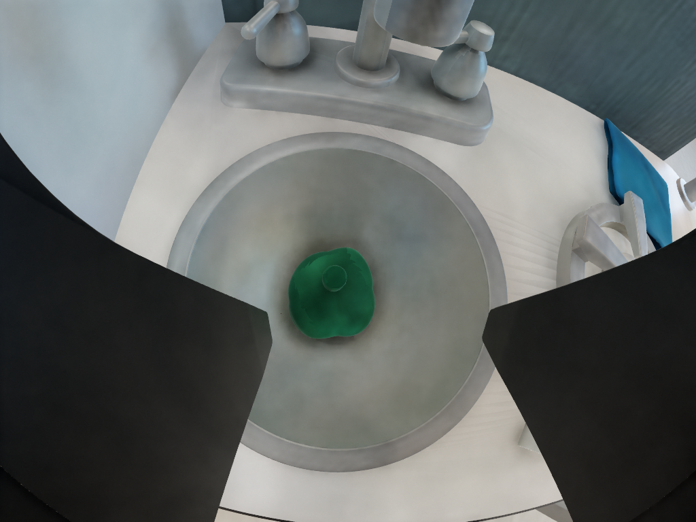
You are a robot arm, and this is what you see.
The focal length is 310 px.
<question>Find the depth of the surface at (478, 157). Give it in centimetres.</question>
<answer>16.2 cm.</answer>
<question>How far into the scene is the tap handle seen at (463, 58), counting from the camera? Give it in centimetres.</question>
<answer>12.7 cm.</answer>
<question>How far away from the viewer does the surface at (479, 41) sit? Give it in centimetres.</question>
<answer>11.5 cm.</answer>
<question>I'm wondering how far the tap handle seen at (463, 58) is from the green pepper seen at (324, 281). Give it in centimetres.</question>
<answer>13.4 cm.</answer>
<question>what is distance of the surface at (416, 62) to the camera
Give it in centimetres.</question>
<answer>16.1 cm.</answer>
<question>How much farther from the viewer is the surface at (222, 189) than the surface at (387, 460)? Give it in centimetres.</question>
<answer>2.5 cm.</answer>
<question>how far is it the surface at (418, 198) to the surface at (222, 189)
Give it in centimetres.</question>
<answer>10.1 cm.</answer>
